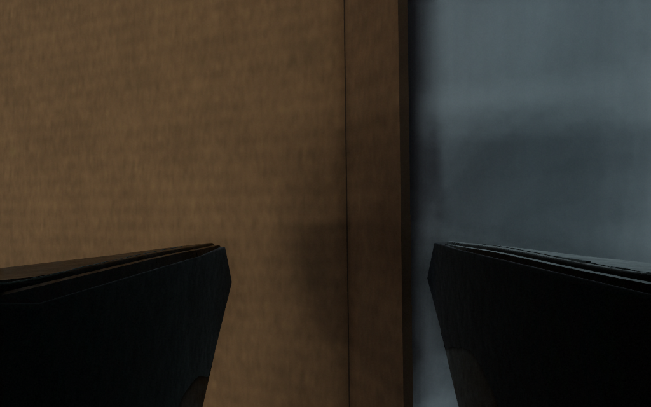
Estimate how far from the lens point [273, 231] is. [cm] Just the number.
13.5
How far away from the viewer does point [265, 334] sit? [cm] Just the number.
13.6
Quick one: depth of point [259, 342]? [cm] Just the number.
13.7
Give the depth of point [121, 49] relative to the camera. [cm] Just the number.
15.8
